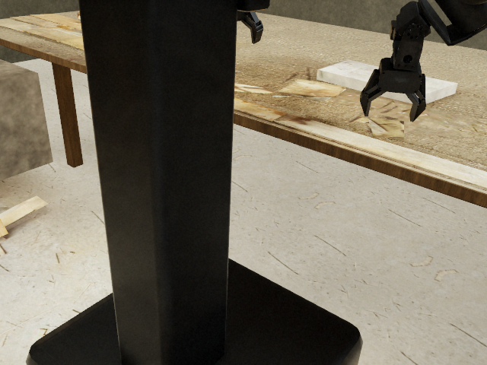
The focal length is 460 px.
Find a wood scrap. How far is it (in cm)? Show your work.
Location: (385, 125)
Edges: (370, 126), (403, 130)
Size in the image = sqrt((403 - 370)**2 + (130 - 126)**2) = 33 px
True size ~ 6.9 cm
Distance = focal length * true size / size in the image = 460 * 6.9 / 33 = 96.2 cm
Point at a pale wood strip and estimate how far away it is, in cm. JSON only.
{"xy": [447, 170], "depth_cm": 81.8}
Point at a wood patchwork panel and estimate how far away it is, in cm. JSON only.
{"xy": [69, 39], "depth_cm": 157.7}
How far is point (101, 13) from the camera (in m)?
0.600
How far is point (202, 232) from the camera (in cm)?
78.7
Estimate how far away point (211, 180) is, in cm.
75.9
